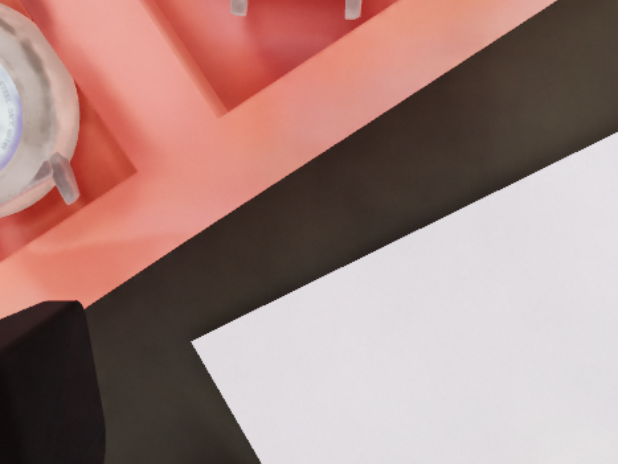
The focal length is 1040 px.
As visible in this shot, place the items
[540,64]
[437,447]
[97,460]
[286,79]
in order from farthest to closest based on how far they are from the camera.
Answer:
[437,447], [540,64], [286,79], [97,460]

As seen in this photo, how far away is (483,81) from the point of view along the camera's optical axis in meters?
0.270

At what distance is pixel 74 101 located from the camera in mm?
203

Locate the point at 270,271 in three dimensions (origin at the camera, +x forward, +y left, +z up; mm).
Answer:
(286, 10, -11)

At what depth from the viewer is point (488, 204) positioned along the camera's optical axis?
27.4cm

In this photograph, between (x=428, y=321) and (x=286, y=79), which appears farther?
(x=428, y=321)

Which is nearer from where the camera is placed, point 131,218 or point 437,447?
point 131,218

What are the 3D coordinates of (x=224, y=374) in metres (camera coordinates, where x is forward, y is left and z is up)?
(0.291, 0.024, -0.040)

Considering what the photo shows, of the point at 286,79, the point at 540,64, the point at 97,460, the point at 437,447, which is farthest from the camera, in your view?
the point at 437,447

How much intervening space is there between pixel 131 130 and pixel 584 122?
0.129 meters

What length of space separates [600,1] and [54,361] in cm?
22.3

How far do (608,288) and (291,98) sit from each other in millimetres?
125

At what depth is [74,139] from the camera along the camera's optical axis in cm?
20.5

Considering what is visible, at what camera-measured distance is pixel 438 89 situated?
27.2cm

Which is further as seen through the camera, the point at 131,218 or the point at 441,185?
the point at 441,185

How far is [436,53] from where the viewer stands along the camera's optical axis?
187 millimetres

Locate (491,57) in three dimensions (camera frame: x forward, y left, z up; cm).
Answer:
(26.9, -4.7, 4.5)

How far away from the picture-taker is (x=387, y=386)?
0.941 ft

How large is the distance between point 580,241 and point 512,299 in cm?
2.4

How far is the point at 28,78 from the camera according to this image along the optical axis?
19.7 cm

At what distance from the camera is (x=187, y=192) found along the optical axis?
197 mm

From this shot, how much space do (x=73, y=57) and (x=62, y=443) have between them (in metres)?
0.131

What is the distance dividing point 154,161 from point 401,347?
112 mm
